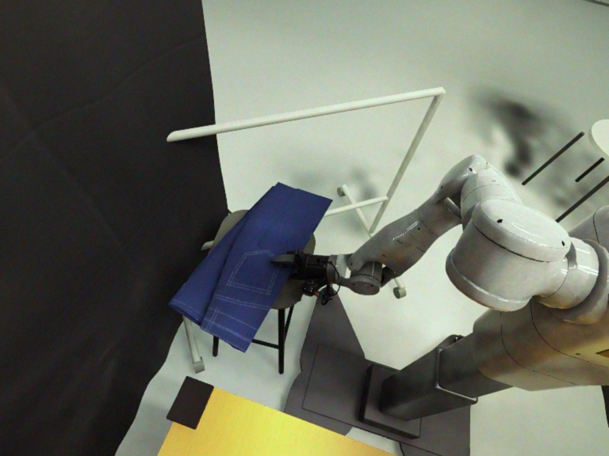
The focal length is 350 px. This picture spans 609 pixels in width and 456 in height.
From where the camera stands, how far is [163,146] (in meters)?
0.864

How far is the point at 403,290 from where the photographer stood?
5.511 ft

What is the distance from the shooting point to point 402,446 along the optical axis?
1.308 metres

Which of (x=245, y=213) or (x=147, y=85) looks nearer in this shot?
(x=147, y=85)

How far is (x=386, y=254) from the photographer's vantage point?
2.573 ft

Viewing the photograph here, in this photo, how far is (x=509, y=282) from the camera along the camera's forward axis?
0.426m

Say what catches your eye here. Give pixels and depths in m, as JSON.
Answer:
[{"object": "blue jeans", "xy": [227, 279], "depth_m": 0.909}]

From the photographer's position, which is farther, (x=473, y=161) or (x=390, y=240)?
(x=390, y=240)

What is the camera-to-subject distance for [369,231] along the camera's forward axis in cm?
180.0

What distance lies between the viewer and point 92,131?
652 mm

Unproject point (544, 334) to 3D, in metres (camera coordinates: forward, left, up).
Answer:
(0.498, -0.343, -0.153)

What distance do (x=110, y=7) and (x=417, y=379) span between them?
112.2 centimetres

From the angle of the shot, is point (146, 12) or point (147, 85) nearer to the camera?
point (146, 12)

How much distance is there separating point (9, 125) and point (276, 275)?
0.613m

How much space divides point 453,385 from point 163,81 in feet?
3.198

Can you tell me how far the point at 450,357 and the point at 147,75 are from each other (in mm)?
951

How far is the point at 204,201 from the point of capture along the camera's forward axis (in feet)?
3.848

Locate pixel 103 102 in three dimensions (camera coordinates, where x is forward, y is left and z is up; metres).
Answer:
(0.635, 0.368, 0.230)
